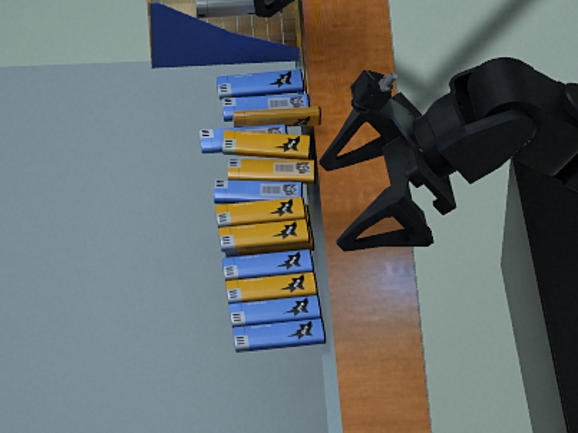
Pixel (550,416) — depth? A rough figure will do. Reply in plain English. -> From where the picture was taken, pixel (550,416) is about 3.9 m away.
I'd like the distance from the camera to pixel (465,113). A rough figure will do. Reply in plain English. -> From the viewpoint of this photo, pixel (465,113) is 3.1 m away.
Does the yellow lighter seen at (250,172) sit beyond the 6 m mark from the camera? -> No.
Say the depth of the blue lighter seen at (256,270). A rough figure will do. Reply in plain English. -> The blue lighter seen at (256,270) sits 3.3 m from the camera.
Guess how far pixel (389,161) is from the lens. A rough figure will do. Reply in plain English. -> The image puts pixel (389,161) at a depth of 3.1 m.
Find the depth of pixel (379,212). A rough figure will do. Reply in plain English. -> Looking through the camera, pixel (379,212) is about 3.1 m away.
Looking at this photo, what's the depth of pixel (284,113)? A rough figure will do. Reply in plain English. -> The distance between the lens and pixel (284,113) is 3.4 m.
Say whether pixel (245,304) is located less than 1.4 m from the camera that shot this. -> No.
